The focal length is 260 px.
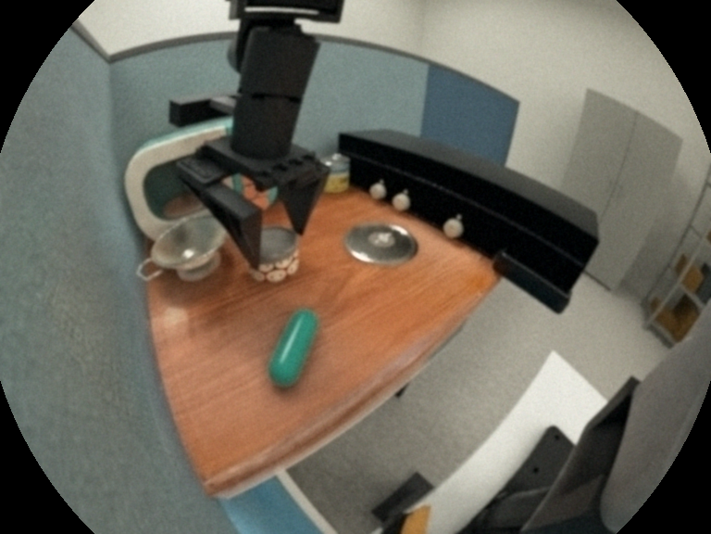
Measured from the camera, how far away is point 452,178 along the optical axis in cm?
32.3

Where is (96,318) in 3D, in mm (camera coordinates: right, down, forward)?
(-161, 32, 99)

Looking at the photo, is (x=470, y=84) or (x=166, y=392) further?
(x=470, y=84)

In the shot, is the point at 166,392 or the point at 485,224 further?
the point at 485,224

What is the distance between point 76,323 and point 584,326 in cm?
206.7

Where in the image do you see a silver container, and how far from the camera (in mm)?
[193, 248], 292 mm

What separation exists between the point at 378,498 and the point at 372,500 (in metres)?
0.020

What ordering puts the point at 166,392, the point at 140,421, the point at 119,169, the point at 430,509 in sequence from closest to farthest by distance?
the point at 140,421 → the point at 430,509 → the point at 166,392 → the point at 119,169

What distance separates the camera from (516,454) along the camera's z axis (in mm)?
148

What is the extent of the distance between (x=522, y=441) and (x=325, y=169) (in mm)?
324

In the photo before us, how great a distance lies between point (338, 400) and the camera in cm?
17.7

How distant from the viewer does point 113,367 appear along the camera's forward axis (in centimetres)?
9.7

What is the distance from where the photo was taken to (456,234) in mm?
342

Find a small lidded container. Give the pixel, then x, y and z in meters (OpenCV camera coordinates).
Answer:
(262, 275), at (-0.101, 0.010, 0.266)

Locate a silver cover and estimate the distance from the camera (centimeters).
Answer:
[380,238], 34.3 centimeters

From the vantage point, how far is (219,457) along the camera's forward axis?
129 millimetres

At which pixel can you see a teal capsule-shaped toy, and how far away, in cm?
[287,355], 17.7 cm

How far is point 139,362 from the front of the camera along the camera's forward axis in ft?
0.462

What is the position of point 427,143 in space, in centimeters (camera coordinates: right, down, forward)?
(13.4, -23.1, 43.1)

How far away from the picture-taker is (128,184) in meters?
0.224

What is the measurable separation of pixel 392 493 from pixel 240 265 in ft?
2.878
